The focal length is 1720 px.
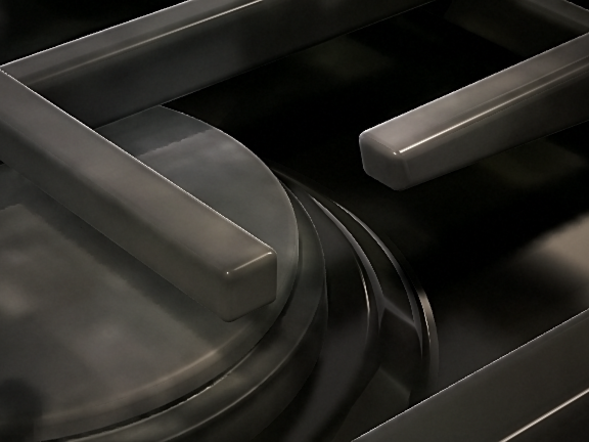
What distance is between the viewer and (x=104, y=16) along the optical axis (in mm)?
447

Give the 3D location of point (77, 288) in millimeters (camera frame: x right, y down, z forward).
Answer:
(-38, 12, 302)

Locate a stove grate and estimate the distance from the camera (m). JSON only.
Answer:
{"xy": [209, 38], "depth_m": 0.329}

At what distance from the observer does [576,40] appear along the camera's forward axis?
0.319 m

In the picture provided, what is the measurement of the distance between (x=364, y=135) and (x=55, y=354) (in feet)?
0.208

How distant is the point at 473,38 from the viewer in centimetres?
43.9

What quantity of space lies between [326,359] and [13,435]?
0.065 meters

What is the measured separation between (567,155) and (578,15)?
47 millimetres

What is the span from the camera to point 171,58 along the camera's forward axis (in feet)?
1.065

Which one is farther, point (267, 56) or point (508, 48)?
point (508, 48)

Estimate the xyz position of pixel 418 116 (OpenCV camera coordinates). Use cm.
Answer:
(2.1, -1.8, 29.4)

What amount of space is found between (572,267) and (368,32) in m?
0.111

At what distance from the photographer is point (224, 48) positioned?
13.09 inches

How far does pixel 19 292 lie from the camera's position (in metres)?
0.301

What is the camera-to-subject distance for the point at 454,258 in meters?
0.356

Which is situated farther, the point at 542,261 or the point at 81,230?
the point at 542,261

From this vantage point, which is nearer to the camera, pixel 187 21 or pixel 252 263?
pixel 252 263

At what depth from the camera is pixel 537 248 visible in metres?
0.359
